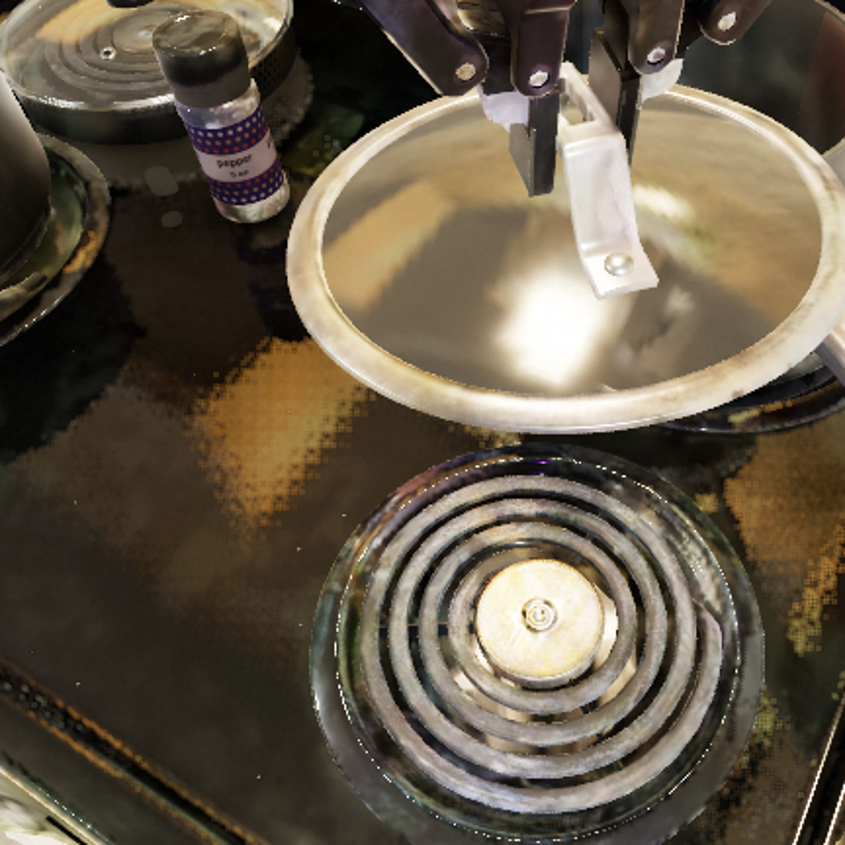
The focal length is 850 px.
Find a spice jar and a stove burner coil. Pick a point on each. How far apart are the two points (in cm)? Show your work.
Spice jar: pixel (253, 167), depth ≈ 48.3 cm
Stove burner coil: pixel (542, 630), depth ≈ 34.4 cm
Offset across the image ≈ 28.2 cm
Depth offset = 48.3 - 34.4 = 13.9 cm
Straight-line distance = √(offset across the image² + depth offset²) = √(28.2² + 13.9²) = 31.4 cm
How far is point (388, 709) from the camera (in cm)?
32.7
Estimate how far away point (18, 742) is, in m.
0.328
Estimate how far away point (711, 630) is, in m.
0.345
